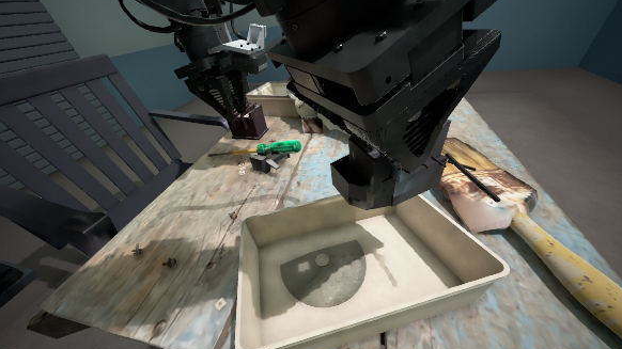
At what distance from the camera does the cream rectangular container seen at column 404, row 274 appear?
About 22.4 cm from the camera.
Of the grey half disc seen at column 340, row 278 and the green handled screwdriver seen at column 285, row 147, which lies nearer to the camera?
The grey half disc, I think.
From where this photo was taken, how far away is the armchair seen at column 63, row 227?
The depth is 41.3 cm.
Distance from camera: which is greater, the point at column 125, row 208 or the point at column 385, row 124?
The point at column 125, row 208 is further.
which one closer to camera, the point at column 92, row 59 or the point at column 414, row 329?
The point at column 414, row 329.
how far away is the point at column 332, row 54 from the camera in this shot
Around 7.6 cm.
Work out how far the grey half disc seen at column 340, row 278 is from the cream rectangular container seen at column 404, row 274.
I get 6.7 cm.
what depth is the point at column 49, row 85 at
Around 62.0 cm.
